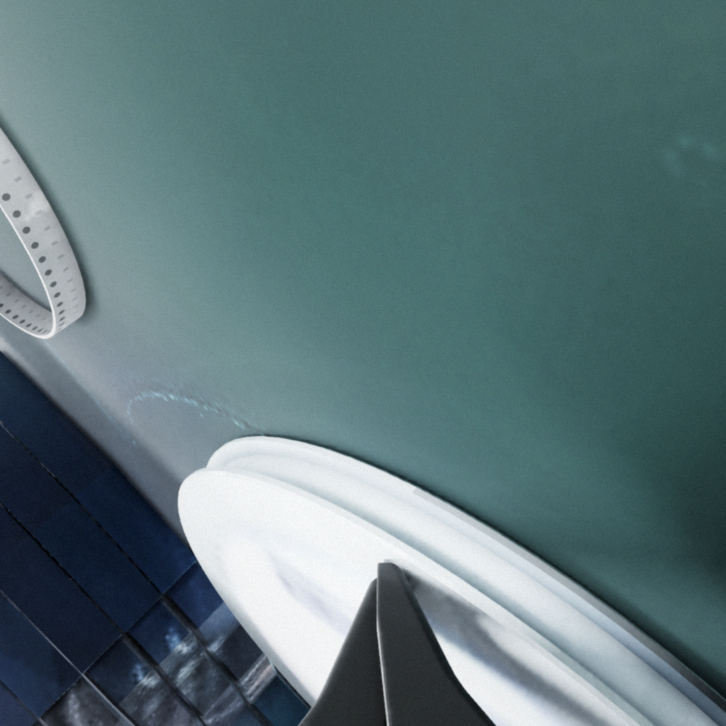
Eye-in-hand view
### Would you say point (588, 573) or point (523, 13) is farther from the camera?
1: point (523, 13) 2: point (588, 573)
2

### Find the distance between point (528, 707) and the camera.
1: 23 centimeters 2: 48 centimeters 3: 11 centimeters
3

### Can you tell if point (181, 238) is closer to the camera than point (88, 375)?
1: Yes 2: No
1

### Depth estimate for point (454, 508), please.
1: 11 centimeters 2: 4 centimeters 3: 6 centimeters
1

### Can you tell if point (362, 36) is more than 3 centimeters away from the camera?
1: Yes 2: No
1

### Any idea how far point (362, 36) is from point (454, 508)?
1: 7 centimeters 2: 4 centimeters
1

